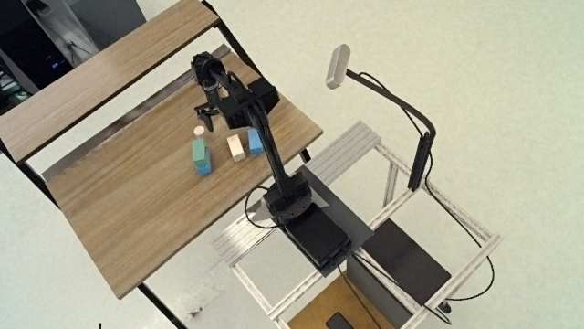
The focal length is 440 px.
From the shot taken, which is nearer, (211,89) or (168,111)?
(211,89)

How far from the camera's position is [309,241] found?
97.4 cm

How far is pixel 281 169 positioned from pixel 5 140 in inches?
28.35

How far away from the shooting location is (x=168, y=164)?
1169mm

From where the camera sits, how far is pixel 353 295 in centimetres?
148.8

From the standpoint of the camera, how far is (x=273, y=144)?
833mm

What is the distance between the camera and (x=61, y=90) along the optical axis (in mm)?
1162

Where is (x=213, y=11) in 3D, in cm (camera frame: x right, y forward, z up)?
(-22.8, 128.0, 44.1)

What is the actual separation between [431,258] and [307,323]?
48.7cm

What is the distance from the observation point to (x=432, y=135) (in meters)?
0.853

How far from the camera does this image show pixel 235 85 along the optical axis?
0.813m

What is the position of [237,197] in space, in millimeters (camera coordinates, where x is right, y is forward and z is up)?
(-134, 1099, -82)

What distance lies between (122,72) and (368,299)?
1.018 m

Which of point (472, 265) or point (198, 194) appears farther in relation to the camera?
point (198, 194)

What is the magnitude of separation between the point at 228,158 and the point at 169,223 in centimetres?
22.1

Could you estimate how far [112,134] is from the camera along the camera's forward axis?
1237 millimetres

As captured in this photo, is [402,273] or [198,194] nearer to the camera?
[198,194]
